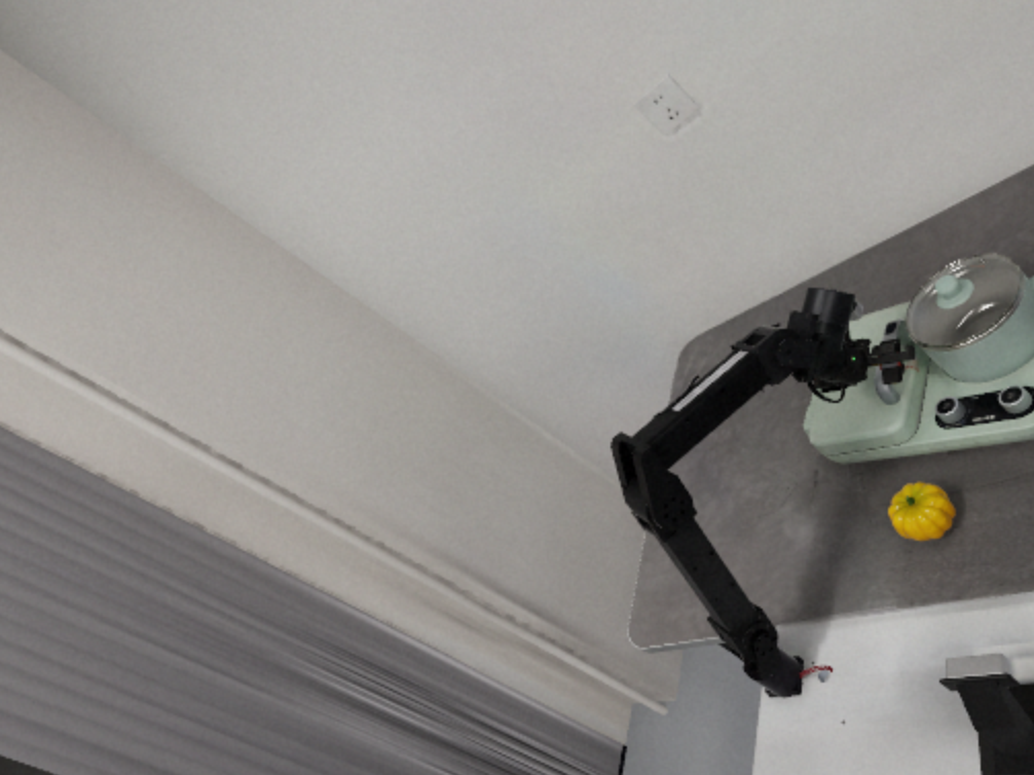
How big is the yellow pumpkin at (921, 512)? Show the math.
True span ≈ 8.1 cm
Opposite edges: (900, 534), (943, 491)
Span in pixels = √((943 − 900)² + (534 − 491)²) = 61 px
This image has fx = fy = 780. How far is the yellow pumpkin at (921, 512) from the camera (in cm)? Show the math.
Distance = focal length × true span / span in pixels = 780 × 8.1 / 61 = 103.6 cm
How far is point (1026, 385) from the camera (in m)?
1.037
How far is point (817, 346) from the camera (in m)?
1.005
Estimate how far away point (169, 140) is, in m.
1.780
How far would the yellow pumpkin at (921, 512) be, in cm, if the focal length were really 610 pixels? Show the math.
Distance = focal length × true span / span in pixels = 610 × 8.1 / 61 = 81.0 cm
